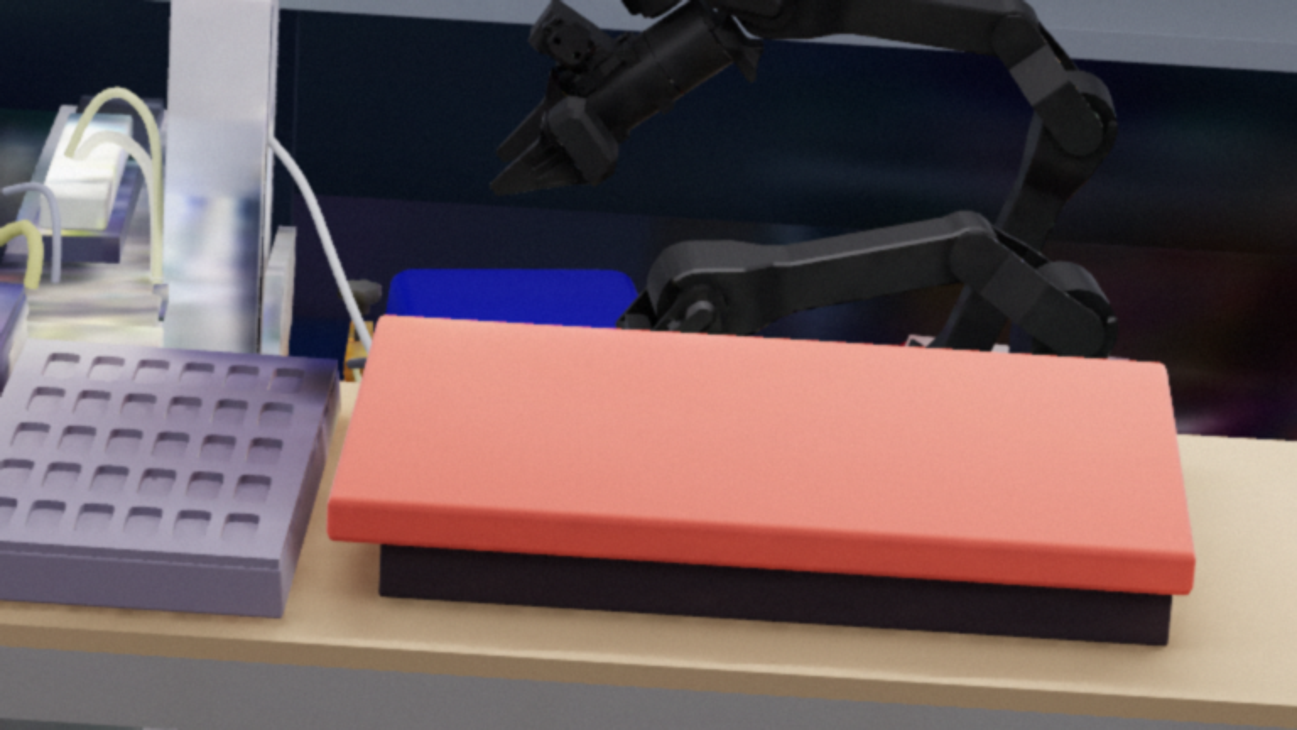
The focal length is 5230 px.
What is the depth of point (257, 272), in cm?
346.9
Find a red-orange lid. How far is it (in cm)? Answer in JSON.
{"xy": [765, 475], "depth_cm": 271.5}
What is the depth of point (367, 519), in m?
2.66
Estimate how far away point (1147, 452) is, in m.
2.78
